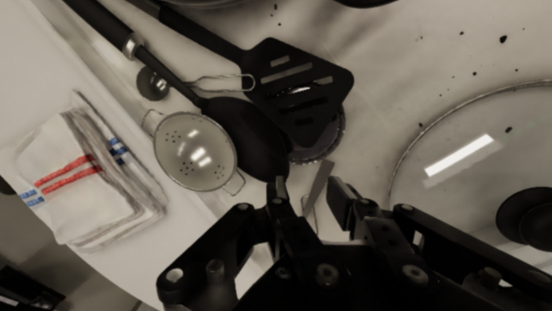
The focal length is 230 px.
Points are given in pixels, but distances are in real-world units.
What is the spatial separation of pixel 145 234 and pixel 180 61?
11.05 inches

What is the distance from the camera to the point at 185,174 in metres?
0.282

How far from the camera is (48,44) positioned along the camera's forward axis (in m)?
0.265

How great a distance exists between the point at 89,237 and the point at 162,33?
0.285 meters

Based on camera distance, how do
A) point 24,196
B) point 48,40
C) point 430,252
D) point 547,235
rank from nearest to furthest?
point 430,252 < point 547,235 < point 48,40 < point 24,196

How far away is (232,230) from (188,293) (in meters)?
0.031

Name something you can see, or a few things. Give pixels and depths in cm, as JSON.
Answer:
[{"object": "metal kitchen utensil", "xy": [196, 140], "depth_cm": 28.5}, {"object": "folded towel", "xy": [84, 192], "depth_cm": 29.3}, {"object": "white striped towel", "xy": [152, 186], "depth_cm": 32.1}, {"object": "black cooking utensil", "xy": [262, 140], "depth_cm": 27.1}, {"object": "black slotted spatula", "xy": [274, 50], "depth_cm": 23.1}]

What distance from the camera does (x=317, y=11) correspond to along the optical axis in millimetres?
224

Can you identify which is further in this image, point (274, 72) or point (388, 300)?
point (274, 72)

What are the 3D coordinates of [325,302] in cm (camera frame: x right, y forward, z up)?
(1.3, 6.3, -4.0)

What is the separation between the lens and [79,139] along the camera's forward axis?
0.847 ft

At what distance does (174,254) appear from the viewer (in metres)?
0.375

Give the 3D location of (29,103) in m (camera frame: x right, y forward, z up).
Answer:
(-0.338, 0.299, 0.071)

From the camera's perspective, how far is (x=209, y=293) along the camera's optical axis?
7.5 centimetres

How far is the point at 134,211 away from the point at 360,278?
294mm

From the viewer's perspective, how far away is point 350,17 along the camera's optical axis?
223mm

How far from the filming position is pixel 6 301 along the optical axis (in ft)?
2.111
